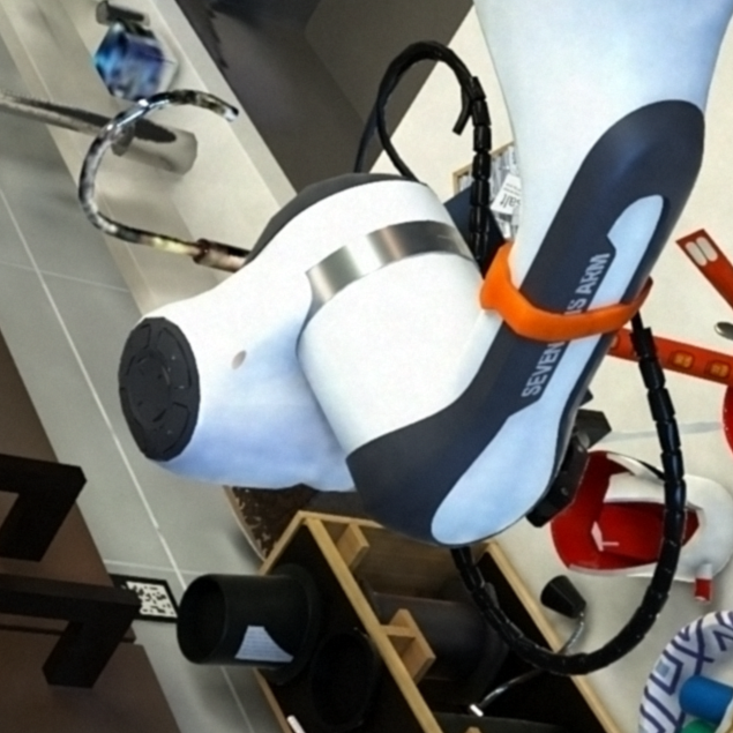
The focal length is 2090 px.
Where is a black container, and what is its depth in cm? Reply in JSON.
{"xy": [219, 616], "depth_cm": 152.8}
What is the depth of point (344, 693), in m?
1.50
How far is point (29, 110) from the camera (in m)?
2.04
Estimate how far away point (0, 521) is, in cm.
100.1
